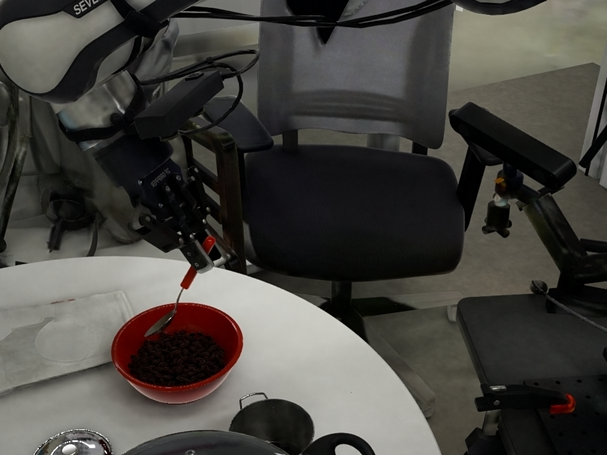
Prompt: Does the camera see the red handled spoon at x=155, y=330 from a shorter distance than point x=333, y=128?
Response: Yes

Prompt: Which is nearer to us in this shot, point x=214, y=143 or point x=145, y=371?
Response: point x=145, y=371

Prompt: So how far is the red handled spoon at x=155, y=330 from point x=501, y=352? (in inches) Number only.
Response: 16.5

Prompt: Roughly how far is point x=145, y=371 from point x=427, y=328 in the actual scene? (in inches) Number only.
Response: 53.5

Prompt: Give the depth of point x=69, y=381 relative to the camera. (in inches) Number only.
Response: 40.6

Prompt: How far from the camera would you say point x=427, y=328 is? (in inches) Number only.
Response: 88.7

